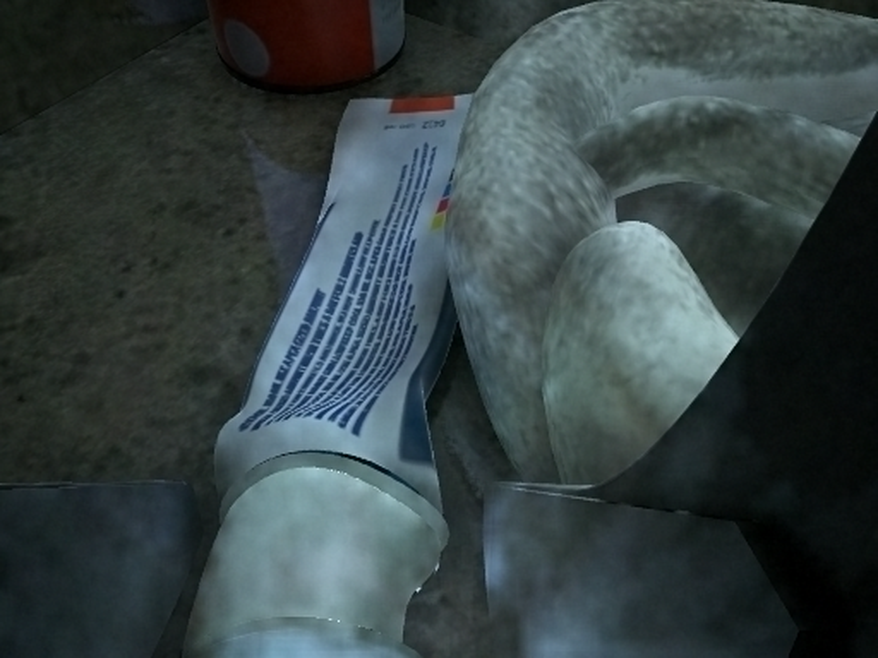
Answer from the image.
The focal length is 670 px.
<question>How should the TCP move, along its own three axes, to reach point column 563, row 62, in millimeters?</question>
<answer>right: 40, then up: 62, then forward: 54</answer>
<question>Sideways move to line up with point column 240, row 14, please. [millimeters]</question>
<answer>left: 38</answer>
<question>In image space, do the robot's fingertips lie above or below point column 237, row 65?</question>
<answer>below</answer>
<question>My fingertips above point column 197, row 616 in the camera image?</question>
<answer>yes</answer>
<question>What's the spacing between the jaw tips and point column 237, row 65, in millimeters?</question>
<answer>148</answer>
